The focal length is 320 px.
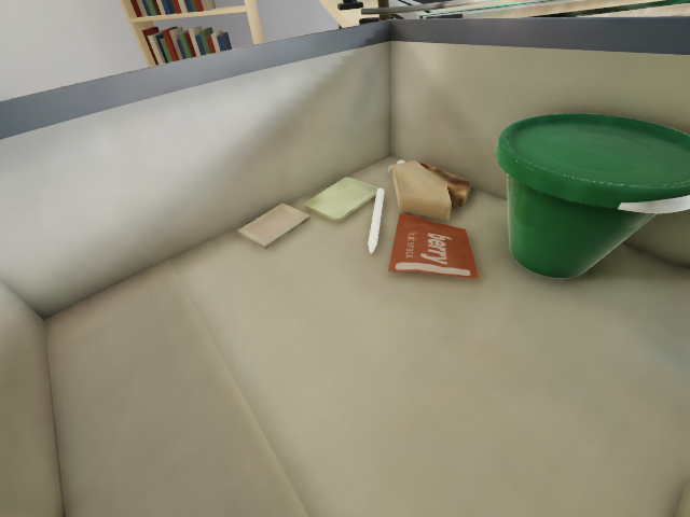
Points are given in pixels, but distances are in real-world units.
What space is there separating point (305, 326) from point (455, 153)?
0.630 ft

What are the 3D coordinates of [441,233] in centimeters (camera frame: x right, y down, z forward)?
(6.6, -1.7, 21.6)

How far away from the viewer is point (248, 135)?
9.03 inches

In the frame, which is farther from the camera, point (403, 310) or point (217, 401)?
point (403, 310)

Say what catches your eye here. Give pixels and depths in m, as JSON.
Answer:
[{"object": "light green slab", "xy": [331, 201], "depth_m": 0.257}, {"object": "white pen", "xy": [377, 206], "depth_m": 0.243}, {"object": "snack packet", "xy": [444, 257], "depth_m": 0.198}, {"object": "tan block", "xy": [413, 192], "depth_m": 0.241}, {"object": "beige rectangular slab", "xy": [274, 221], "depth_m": 0.245}, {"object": "green round lid tub", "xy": [578, 162], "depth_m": 0.146}]

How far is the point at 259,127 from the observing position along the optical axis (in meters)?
0.232

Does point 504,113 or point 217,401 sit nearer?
point 217,401

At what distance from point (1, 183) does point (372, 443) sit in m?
0.213

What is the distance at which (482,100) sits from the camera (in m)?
0.228

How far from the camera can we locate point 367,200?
25.9 cm

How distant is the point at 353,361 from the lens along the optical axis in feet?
0.511

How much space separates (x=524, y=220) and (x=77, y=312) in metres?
0.265

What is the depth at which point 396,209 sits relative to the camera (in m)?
0.252

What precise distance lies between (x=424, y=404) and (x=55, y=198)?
0.713ft

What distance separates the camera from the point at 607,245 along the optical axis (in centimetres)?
15.4

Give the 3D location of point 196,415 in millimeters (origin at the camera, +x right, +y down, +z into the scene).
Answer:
(-66, 70, 141)

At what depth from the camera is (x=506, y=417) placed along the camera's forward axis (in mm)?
131

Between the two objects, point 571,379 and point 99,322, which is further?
point 99,322
